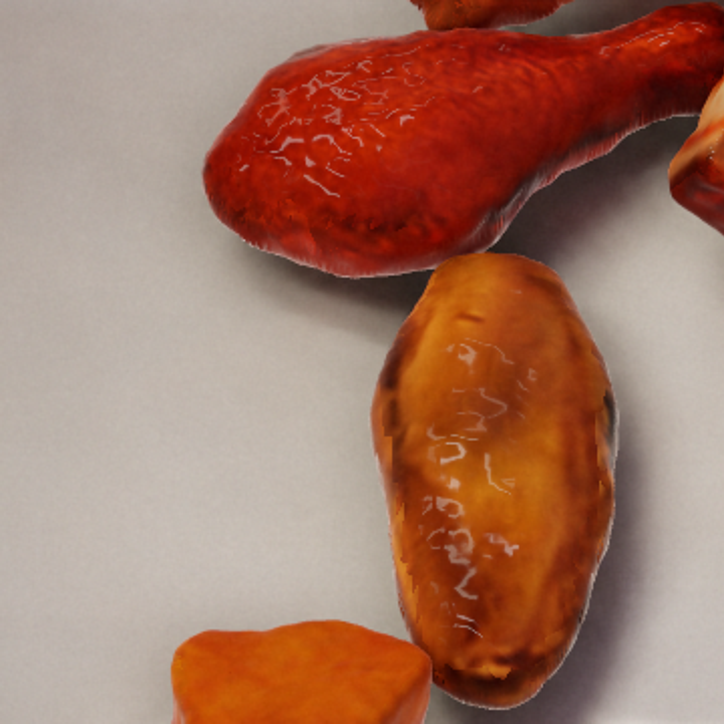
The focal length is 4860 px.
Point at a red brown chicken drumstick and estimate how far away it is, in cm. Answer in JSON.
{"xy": [459, 101], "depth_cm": 67.3}
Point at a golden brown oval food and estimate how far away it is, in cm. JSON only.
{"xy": [497, 523], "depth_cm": 64.0}
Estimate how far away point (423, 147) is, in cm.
67.0
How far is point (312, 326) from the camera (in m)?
0.685
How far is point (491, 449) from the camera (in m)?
0.646
